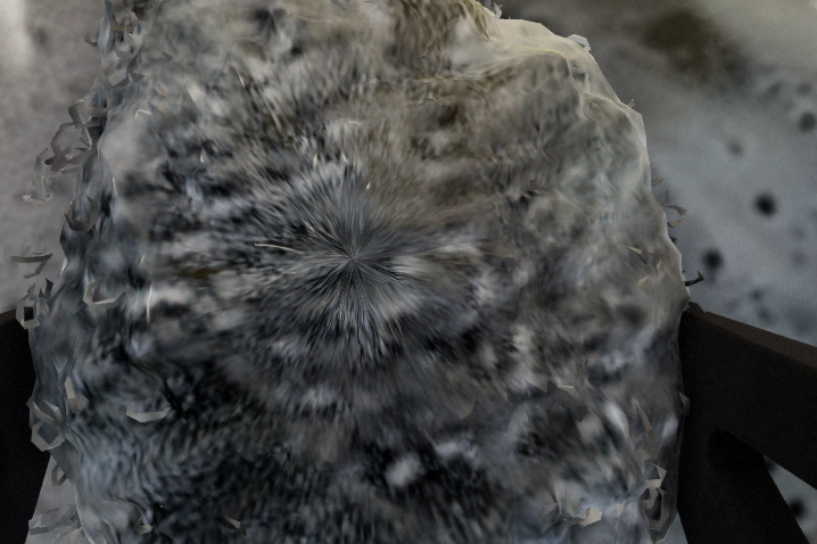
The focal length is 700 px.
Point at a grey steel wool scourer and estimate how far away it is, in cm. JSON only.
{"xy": [371, 208], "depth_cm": 6.5}
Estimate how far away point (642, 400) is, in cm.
7.2
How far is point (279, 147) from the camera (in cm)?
7.0
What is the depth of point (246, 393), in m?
0.067
